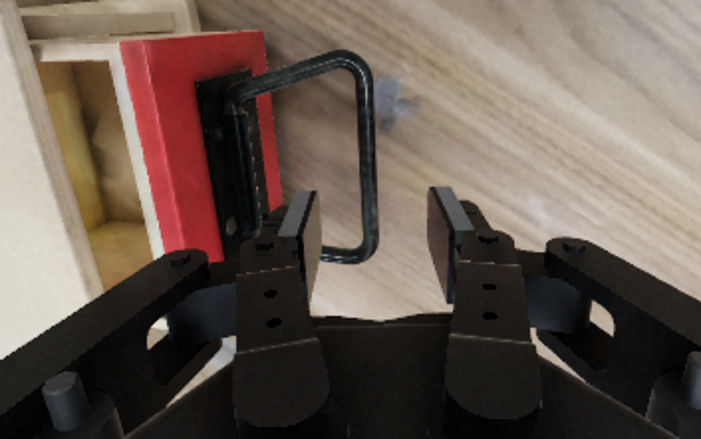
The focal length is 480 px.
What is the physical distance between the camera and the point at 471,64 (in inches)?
8.70

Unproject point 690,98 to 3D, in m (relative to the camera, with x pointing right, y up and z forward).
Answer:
(0.148, 0.053, 0.201)

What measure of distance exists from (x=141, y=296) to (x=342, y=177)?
0.174 m

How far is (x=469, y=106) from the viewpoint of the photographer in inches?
9.01

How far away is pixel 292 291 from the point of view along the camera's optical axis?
0.088 m

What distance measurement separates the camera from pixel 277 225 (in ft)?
0.460

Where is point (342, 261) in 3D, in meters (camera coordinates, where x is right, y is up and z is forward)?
(-0.003, -0.019, 0.226)

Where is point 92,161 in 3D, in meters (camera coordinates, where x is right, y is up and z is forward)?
(-0.151, 0.035, 0.288)

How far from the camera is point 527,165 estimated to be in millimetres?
233

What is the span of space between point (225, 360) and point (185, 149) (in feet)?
0.684

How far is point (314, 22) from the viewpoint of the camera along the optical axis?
0.768ft

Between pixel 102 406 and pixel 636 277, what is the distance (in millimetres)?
101

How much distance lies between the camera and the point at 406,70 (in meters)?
0.231

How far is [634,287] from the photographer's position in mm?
92

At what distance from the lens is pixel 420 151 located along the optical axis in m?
0.245
